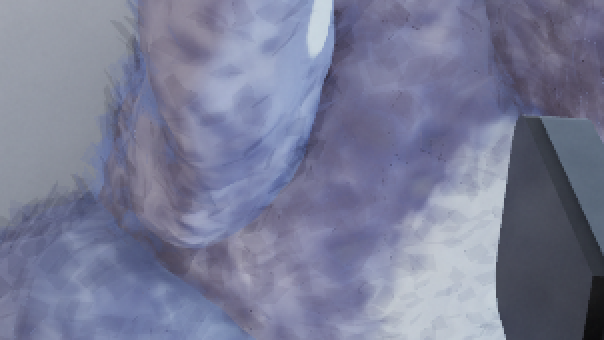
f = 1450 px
the spot at pixel (445,329) z-depth (cm): 27.2
the spot at pixel (67,91)/the spot at pixel (529,297) closer to camera: spot at pixel (529,297)
farther object (the spot at pixel (19,15) | the spot at pixel (207,103)): spot at pixel (19,15)
the spot at pixel (197,129) z distance from camera (cm): 21.0
camera depth of the spot at pixel (271,129) (cm): 21.5
